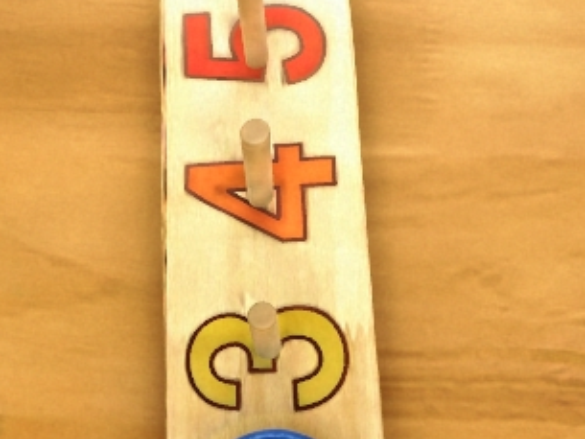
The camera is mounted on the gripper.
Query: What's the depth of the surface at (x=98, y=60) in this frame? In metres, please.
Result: The camera is 0.279 metres from the surface at (x=98, y=60).
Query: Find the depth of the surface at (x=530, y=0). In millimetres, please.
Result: Estimated at 281 millimetres.
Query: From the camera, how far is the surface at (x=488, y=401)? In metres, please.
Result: Estimated at 0.243 metres.
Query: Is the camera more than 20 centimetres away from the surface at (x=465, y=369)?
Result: yes
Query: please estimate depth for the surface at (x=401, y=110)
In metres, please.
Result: It's 0.271 metres away.
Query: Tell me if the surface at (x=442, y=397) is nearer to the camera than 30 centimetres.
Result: yes
